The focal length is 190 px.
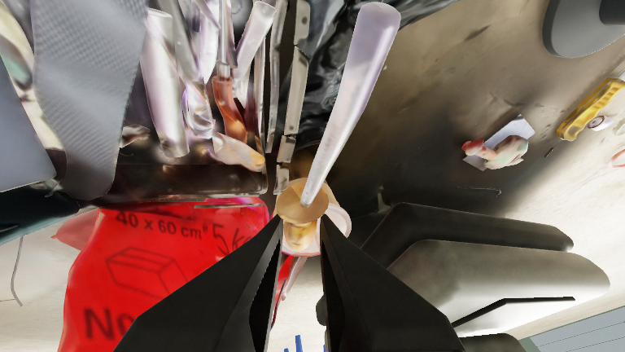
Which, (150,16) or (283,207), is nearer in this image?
(283,207)

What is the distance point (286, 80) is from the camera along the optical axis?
193 mm

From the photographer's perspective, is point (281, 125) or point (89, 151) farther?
point (281, 125)

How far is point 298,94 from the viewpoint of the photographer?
0.553 feet

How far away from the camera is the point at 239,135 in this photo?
0.207m

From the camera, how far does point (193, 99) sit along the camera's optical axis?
0.167 meters

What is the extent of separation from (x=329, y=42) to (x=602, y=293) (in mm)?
687

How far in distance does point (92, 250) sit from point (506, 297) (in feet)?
1.721

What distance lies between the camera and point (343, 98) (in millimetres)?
31

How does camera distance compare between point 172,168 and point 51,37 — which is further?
point 172,168

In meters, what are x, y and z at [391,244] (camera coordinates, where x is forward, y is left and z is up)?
(0.342, -0.140, -0.123)

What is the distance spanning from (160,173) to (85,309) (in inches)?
5.75

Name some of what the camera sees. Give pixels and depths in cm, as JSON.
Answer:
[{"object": "white paper card", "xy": [521, 127], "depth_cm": 32.8}, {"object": "yellow handled wire brush", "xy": [591, 108], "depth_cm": 31.6}, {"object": "long whitish cylinder", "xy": [170, 112], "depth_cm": 16.3}]

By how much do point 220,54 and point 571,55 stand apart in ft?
1.449

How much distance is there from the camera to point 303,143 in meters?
0.249

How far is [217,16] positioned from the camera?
5.63 inches

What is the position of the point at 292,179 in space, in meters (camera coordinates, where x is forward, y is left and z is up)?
(0.241, 0.025, -0.005)

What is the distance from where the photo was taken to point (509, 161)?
0.356 m
